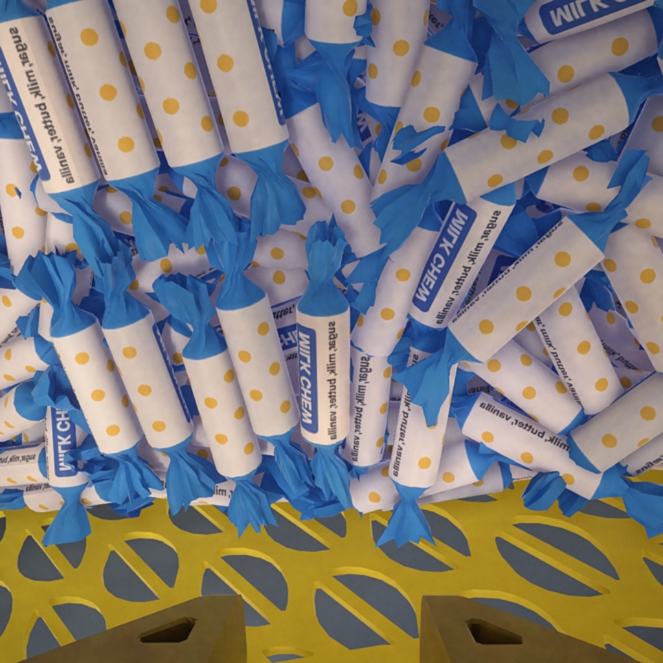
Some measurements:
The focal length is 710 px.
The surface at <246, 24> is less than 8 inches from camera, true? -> Yes
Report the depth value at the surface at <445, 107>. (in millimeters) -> 143 millimeters
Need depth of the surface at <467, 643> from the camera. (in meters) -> 0.076 meters
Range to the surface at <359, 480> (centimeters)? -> 19.3 centimeters
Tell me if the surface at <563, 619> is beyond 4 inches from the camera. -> Yes
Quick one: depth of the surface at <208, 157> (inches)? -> 5.7 inches
